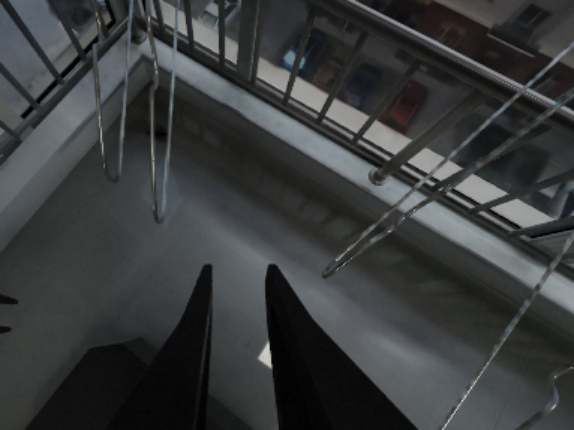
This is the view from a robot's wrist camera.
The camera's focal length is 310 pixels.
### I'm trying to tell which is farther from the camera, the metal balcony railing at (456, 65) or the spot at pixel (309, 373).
The metal balcony railing at (456, 65) is deeper.

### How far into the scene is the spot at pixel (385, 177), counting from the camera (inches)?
Estimated at 45.1 inches.

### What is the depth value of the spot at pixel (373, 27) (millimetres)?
734 millimetres or so.

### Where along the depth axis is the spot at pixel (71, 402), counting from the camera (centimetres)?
The camera is 65.4 centimetres from the spot at pixel (71, 402).

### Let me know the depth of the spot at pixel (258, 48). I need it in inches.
Depth: 36.7 inches.

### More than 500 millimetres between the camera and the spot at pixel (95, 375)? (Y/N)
Y

